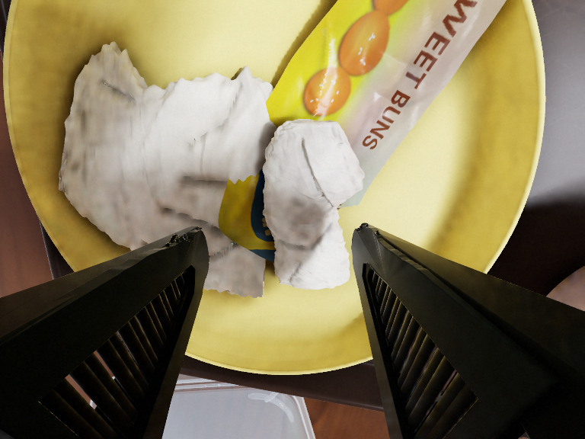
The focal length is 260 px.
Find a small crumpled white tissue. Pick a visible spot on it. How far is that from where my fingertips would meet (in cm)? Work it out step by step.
Where the fingertips would meet: pixel (284, 242), depth ~ 8.4 cm
Small crumpled white tissue: pixel (295, 185), depth ~ 9.5 cm
Ahead = object depth - fingertip depth = 9.5 - 8.4 = 1.1 cm
Right of the fingertips ~ 0.4 cm
Down from the fingertips ~ -1.9 cm
Total distance = sqrt(ahead**2 + right**2 + down**2) = sqrt(1.1**2 + 0.4**2 + (-1.9)**2) = 2.2 cm
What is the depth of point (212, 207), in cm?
11.0
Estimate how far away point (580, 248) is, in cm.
11.1
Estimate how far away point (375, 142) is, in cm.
9.8
